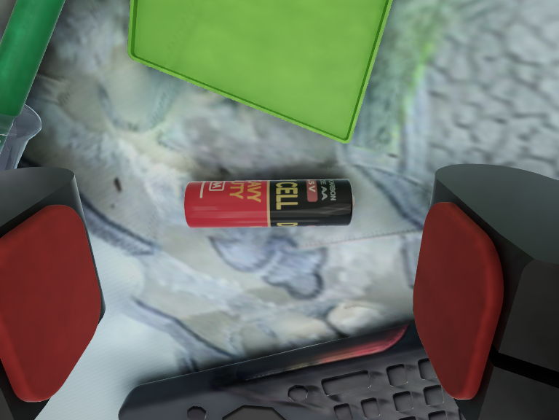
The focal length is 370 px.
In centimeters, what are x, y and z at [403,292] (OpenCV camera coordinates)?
(4.4, 2.9, 13.3)

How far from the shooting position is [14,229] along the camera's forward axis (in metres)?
0.065

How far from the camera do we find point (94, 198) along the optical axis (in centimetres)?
11.9

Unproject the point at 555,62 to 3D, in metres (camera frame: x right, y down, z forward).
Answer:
(0.076, -0.041, 0.102)

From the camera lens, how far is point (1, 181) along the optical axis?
0.084 meters

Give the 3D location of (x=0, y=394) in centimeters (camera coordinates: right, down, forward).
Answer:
(-4.7, 3.1, 6.3)

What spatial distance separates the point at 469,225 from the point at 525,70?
66 mm

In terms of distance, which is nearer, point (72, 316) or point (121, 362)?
point (72, 316)

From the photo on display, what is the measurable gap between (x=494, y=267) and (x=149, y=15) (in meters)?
0.097

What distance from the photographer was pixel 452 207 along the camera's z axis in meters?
0.073

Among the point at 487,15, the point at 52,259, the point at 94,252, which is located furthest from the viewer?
the point at 94,252

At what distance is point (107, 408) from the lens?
15.7 cm

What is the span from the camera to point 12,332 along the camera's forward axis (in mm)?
62

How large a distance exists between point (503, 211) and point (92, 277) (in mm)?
89

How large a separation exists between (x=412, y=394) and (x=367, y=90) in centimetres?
10.6

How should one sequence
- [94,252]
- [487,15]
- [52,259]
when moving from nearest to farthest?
[52,259] < [487,15] < [94,252]

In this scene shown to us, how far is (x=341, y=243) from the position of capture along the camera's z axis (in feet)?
0.411

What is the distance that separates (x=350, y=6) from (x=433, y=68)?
29 mm

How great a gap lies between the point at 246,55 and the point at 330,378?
107 millimetres

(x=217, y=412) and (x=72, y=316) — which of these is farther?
(x=217, y=412)

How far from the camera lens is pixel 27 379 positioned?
6.5cm

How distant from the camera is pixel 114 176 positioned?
0.380 feet

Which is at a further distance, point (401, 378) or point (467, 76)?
point (401, 378)
